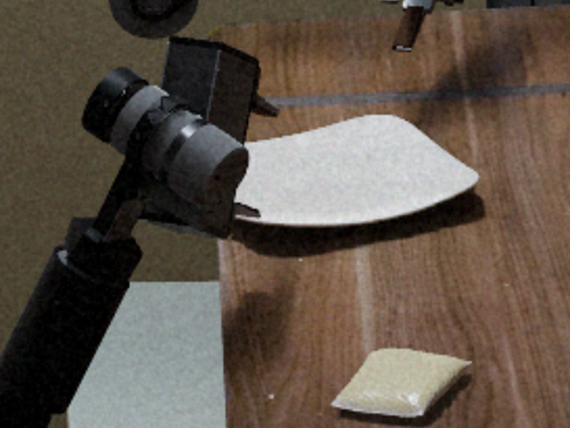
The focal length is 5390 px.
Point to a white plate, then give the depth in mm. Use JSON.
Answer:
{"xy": [393, 151], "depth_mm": 4472}

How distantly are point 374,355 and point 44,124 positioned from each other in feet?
6.675

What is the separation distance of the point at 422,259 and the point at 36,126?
1.819 metres

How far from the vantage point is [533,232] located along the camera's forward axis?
4322mm

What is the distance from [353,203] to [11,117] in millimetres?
1704

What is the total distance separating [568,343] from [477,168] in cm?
38.8

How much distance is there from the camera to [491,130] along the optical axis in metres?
4.545

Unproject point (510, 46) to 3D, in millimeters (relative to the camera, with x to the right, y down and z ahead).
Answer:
(198, -147, 4738)

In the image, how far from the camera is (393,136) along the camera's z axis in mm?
4490

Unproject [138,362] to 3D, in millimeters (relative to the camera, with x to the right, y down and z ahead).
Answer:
(-150, 152, 5545)

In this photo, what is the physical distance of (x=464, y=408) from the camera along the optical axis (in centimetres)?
400.0

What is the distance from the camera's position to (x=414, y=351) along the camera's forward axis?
405.7 cm

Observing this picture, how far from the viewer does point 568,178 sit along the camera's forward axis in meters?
4.431

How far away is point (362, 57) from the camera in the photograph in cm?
473.2

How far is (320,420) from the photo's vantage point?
399.2cm
